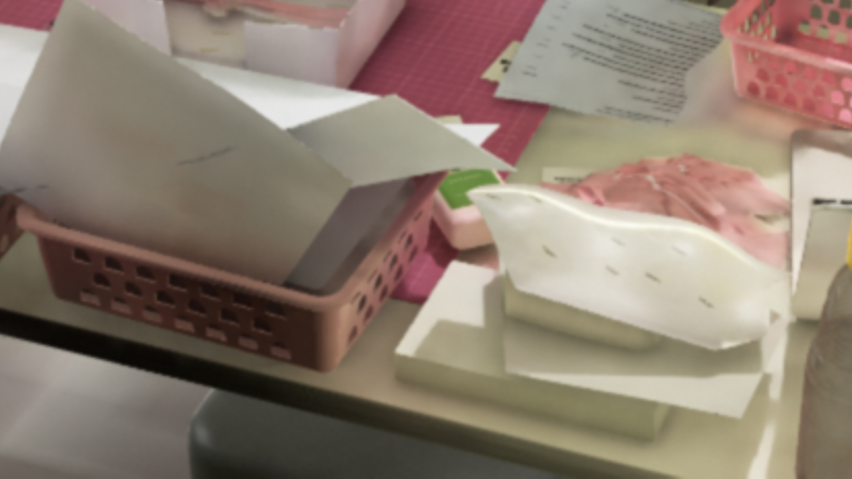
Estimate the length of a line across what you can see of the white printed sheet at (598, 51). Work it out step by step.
True span ~ 13.3 cm
Endpoints: (530, 27), (684, 82)
Span in pixels = sqrt((684 - 530)**2 + (82 - 27)**2) = 164 px
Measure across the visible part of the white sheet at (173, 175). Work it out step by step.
True span ~ 20.8 cm
Endpoints: (27, 84), (301, 255)
Span in pixels = sqrt((301 - 27)**2 + (255 - 84)**2) = 323 px
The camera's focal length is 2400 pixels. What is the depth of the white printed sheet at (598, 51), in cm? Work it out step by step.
Distance from the camera = focal length * true span / span in pixels = 2400 * 13.3 / 164 = 194.6 cm
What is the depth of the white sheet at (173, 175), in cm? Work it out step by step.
Distance from the camera = focal length * true span / span in pixels = 2400 * 20.8 / 323 = 154.6 cm
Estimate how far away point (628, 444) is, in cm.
154.4
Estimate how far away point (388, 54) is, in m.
1.92
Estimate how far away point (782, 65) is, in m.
1.83
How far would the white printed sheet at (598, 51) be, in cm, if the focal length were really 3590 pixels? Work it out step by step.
Distance from the camera = focal length * true span / span in pixels = 3590 * 13.3 / 164 = 291.1 cm
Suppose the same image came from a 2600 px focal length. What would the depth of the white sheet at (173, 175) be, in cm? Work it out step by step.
Distance from the camera = focal length * true span / span in pixels = 2600 * 20.8 / 323 = 167.4 cm
